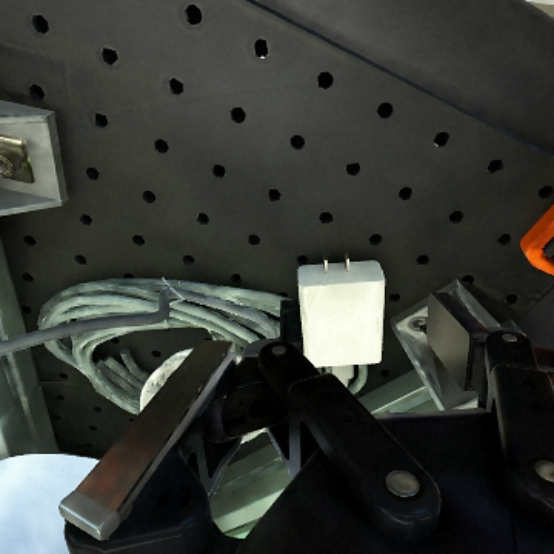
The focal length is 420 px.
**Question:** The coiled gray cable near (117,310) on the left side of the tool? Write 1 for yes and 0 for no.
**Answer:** 1

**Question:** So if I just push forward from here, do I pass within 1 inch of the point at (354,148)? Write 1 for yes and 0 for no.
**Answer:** 0

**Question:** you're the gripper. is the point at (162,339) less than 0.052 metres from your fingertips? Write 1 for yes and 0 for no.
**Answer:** 0

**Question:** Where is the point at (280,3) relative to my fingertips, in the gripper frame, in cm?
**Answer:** Left 3.2 centimetres, then up 11.3 centimetres, then forward 2.2 centimetres.

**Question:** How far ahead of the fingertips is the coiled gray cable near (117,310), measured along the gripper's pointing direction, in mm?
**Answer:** Around 35 millimetres.

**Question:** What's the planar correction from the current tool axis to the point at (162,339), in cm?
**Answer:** Left 10.2 centimetres, then down 4.4 centimetres.

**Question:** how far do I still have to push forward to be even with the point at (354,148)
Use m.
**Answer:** Around 0.021 metres.

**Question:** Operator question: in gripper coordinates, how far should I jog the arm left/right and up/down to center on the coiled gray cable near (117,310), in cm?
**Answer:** Left 11.3 centimetres, then down 1.3 centimetres.

